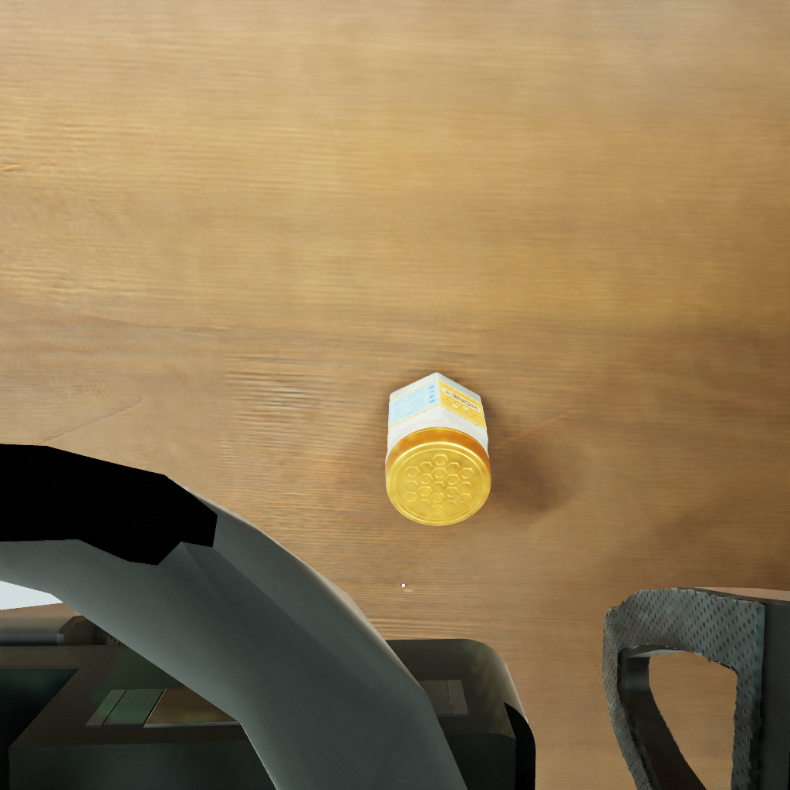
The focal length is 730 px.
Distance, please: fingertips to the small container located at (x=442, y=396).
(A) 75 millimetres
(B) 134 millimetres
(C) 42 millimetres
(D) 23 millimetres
(B) 134 millimetres
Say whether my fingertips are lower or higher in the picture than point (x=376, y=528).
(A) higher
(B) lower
(B) lower
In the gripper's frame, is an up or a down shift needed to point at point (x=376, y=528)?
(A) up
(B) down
(B) down
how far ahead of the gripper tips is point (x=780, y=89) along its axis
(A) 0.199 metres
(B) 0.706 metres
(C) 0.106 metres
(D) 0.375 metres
(C) 0.106 metres
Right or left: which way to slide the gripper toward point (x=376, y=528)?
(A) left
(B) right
(A) left
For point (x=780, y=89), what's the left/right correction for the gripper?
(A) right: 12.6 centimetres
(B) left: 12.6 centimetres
(A) right: 12.6 centimetres
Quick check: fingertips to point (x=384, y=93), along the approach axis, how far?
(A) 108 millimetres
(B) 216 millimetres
(A) 108 millimetres
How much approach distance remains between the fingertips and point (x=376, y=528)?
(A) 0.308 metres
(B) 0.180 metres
(B) 0.180 metres
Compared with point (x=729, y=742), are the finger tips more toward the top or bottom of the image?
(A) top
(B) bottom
(A) top
